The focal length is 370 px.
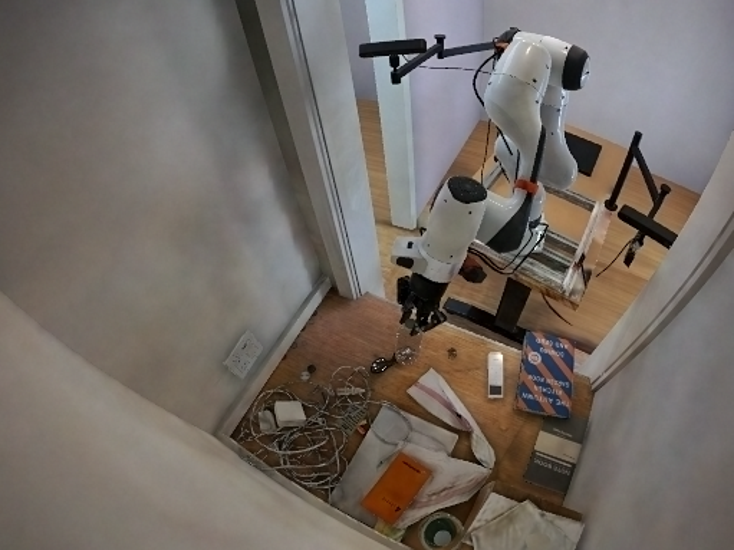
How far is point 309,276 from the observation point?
3.578 ft

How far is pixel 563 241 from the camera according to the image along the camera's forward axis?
1.161 metres

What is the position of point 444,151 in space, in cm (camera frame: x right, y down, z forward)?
(54.3, -86.3, 242.3)

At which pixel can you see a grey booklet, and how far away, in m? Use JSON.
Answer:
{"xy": [559, 457], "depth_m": 0.771}

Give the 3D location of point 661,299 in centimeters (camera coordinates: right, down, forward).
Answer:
(59.8, 5.0, 57.5)

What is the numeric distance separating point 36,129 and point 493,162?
161.1cm

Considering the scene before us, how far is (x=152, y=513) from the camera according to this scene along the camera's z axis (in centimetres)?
19.0

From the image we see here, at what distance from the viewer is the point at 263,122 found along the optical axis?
706 mm

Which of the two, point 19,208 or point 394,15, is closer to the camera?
point 19,208

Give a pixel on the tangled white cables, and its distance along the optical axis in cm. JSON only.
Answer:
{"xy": [275, 445], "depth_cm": 88.4}

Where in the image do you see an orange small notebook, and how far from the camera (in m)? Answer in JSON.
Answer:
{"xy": [401, 490], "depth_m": 0.765}

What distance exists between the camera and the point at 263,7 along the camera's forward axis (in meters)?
0.484

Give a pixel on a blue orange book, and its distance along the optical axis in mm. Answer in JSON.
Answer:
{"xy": [536, 376], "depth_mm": 886}

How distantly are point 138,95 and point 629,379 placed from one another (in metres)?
1.092

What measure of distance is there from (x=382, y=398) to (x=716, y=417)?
30.97 inches

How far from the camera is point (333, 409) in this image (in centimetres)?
94.4

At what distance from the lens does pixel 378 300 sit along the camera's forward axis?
44.92 inches

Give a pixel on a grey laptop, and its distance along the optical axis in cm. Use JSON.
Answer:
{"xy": [367, 461], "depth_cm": 83.6}

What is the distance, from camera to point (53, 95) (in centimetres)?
31.6

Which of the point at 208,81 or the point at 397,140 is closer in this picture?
the point at 208,81

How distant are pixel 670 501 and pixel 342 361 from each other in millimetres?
873

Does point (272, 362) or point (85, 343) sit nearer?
point (85, 343)
